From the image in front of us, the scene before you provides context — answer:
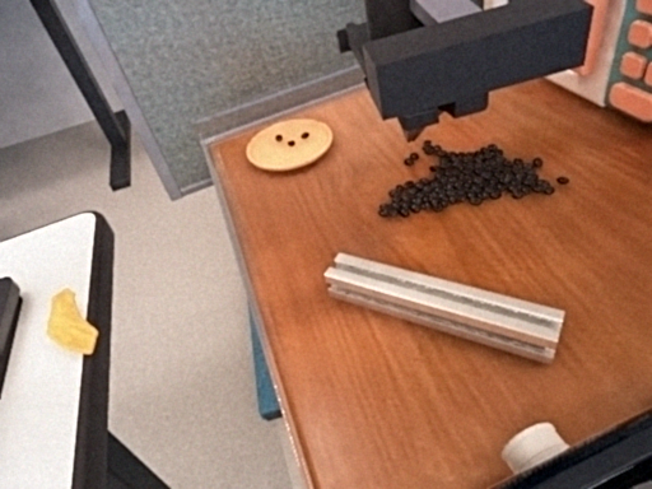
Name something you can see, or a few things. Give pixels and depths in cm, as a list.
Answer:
- white grooved rail (381,293): 28.1 cm

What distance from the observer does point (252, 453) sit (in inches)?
39.14

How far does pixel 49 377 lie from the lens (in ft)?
0.988

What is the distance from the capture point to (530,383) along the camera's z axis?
0.246 metres

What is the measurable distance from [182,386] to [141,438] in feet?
0.455

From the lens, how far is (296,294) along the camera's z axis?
318mm

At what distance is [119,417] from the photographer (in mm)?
1114

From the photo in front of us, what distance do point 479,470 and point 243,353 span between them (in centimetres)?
101.2

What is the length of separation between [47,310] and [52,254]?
0.216 feet

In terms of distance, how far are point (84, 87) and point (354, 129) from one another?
1.745 meters

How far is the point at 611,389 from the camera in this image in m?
0.236

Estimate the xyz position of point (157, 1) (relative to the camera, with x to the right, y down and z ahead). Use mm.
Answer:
(-140, -201, 397)

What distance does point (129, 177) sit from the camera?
185.0 centimetres

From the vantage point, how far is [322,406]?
0.843 feet

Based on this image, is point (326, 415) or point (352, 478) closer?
point (352, 478)

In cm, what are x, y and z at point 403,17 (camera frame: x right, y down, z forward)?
(4.1, -12.0, 25.3)

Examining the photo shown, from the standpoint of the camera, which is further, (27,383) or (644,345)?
(27,383)

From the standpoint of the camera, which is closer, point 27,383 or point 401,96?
point 401,96
